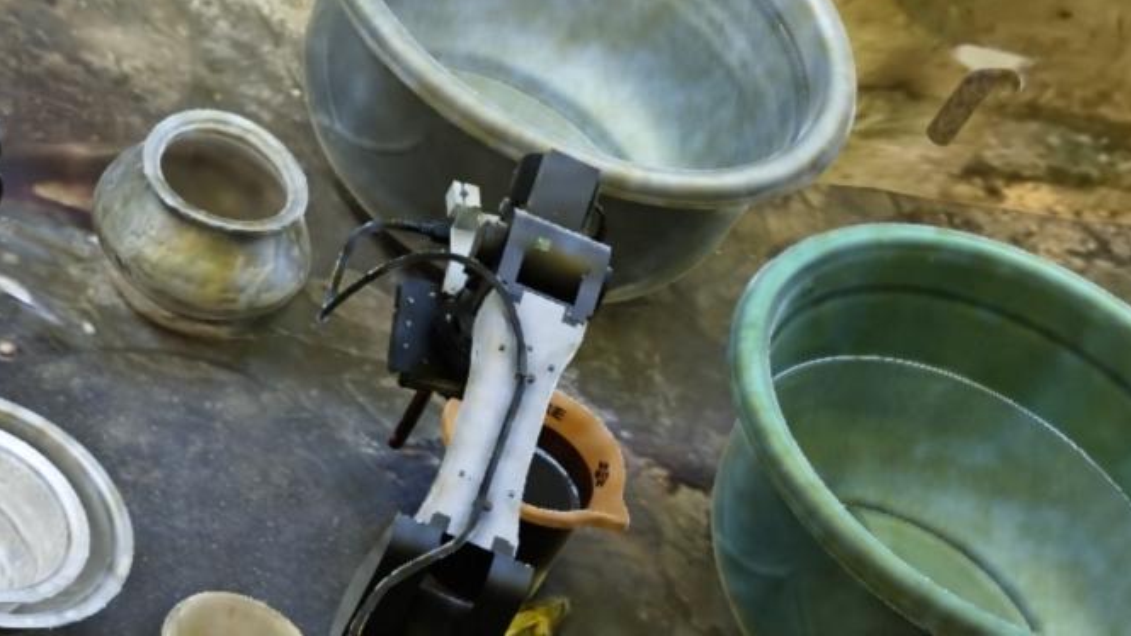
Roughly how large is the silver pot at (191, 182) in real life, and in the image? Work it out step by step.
Real span ≈ 16.1 cm
Opposite edges: (92, 220), (304, 209)
Span in the image = √((304 − 92)² + (220 − 209)²) = 212 px
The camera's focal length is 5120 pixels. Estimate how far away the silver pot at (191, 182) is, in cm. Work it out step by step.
Depth = focal length × real span ÷ span in the image = 5120 × 16.1 ÷ 212 = 388.8 cm
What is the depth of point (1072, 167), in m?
4.49
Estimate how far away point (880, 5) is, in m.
4.35
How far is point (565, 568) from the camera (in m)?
3.86
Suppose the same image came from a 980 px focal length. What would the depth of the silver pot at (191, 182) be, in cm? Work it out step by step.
Depth = focal length × real span ÷ span in the image = 980 × 16.1 ÷ 212 = 74.4 cm
